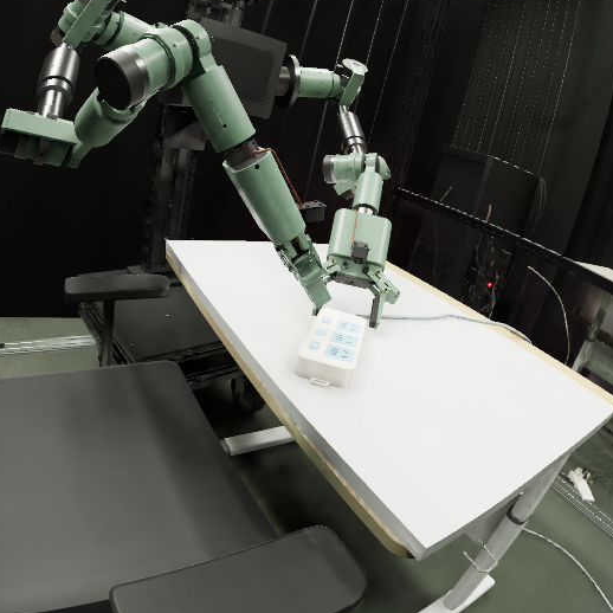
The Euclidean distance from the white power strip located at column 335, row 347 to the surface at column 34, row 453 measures 0.47 m.
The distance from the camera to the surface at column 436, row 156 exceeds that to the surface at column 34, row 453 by 1.54 m.
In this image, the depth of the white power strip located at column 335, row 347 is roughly 0.51 m.
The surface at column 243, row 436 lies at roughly 1.24 m from the camera.
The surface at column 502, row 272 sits 2.11 m from the camera.
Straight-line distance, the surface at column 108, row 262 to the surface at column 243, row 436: 1.00 m.
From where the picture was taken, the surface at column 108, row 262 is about 1.70 m away.
